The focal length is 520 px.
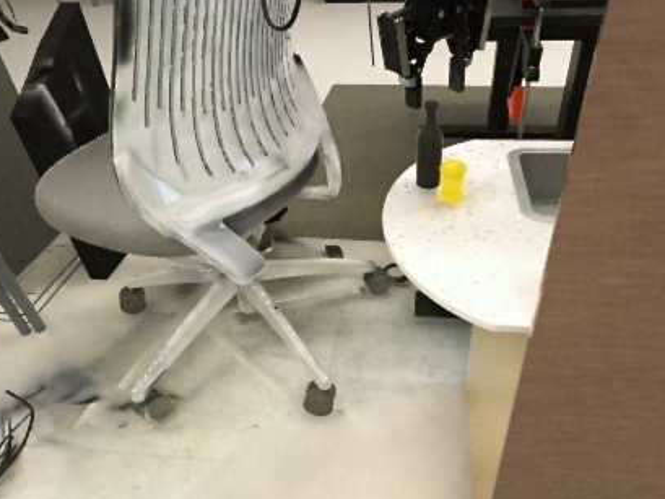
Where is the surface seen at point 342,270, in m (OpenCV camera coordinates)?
(0.029, 0.055, 1.269)

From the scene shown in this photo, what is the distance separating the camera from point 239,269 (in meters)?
0.86

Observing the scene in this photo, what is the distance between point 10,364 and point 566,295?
1289 mm

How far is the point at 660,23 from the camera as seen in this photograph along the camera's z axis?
0.973 feet

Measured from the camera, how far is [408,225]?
0.60 metres

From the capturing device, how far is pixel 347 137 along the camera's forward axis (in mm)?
2104

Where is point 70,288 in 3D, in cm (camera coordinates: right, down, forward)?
(-71.4, 11.2, 147.5)

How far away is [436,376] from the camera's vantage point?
1.12 m

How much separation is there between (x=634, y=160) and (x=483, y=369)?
533 mm

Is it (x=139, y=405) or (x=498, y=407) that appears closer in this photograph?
(x=498, y=407)

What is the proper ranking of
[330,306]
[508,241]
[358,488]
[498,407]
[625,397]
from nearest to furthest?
[625,397] → [508,241] → [498,407] → [358,488] → [330,306]

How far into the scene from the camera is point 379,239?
1536mm

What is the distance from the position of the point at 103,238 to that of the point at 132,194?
16.3 centimetres

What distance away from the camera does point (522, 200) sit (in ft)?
2.05

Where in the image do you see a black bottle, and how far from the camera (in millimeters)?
(428,171), 648 millimeters

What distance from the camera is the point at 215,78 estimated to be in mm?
791

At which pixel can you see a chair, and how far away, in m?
(181, 39), 0.708 m

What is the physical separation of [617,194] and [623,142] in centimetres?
4.1

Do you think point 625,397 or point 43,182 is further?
point 43,182
